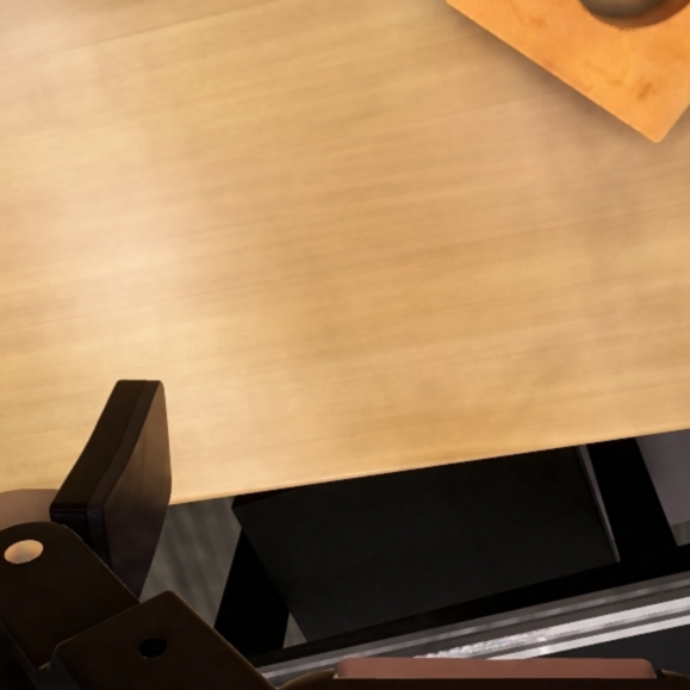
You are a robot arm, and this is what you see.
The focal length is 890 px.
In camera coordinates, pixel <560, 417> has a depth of 326 millimeters.
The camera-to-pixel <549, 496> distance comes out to 1063 millimeters.
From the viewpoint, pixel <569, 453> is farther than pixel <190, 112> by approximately 751 millimeters.
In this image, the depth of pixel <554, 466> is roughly 1043 millimeters.
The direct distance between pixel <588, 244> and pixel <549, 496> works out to 814 millimeters.
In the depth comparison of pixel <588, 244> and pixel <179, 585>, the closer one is pixel <588, 244>.
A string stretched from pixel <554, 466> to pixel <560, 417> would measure 745 millimeters.
